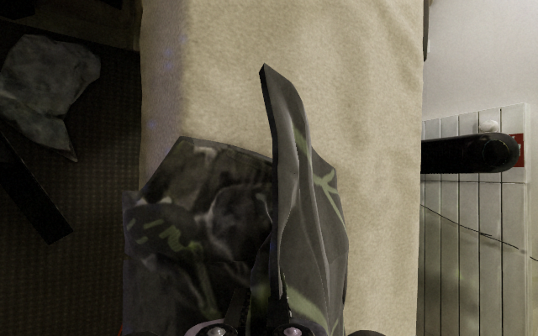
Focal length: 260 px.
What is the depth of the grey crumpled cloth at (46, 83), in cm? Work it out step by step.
True span ≈ 39.0 cm
Opposite edges: (32, 141), (58, 41)
Span in the image = √((58 - 32)² + (141 - 41)²) = 103 px
Distance = focal length · true span / span in the image = 260 · 39.0 / 103 = 98.4 cm
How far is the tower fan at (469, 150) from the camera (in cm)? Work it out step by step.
True span ≈ 13.8 cm
Opposite edges: (469, 134), (470, 173)
Span in the image = √((470 - 469)² + (173 - 134)²) = 39 px
Distance = focal length · true span / span in the image = 260 · 13.8 / 39 = 92.0 cm
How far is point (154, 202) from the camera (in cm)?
19.0
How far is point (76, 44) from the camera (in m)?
1.01
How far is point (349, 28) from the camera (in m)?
0.32
